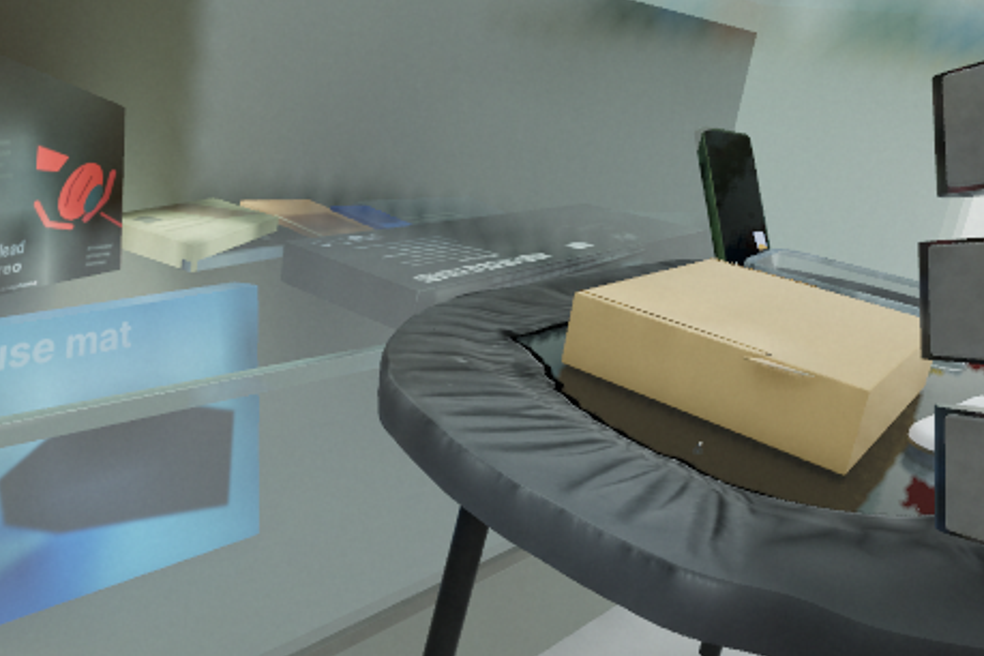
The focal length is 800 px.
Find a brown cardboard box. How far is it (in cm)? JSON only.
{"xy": [794, 367], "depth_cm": 39.2}
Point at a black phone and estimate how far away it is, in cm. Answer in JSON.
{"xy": [744, 202], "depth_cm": 78.8}
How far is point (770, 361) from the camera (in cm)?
40.0
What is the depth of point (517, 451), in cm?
35.4
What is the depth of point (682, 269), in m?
0.568
